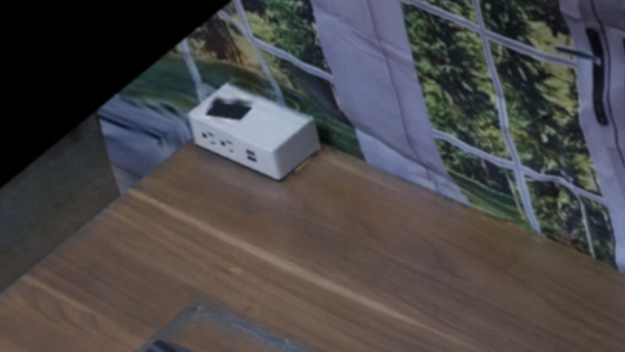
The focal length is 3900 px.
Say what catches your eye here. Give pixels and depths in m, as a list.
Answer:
- white small box [226,116]: 4.443 m

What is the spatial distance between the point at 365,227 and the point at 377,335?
184 millimetres

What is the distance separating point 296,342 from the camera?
4.187 m

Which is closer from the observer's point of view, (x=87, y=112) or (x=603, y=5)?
(x=87, y=112)

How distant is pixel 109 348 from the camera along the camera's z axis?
4246mm

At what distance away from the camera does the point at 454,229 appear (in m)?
4.276

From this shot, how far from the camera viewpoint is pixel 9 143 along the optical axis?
6.338 feet

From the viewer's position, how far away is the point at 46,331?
4.291 meters

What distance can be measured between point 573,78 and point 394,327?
37.1cm

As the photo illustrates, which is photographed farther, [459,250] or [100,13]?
[459,250]

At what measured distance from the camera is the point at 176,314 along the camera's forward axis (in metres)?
4.265

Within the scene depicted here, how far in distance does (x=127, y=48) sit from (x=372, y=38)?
221.8cm

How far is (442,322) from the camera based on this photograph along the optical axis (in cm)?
416.0

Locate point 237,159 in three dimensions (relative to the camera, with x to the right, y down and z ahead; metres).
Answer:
(-0.085, -0.019, 4.438)

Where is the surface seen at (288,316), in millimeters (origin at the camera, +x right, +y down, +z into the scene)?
(-26, 152, 4223)

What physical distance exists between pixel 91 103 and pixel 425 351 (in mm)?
2189

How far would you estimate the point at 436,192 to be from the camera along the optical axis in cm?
433.2

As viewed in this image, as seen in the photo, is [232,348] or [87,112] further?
[232,348]
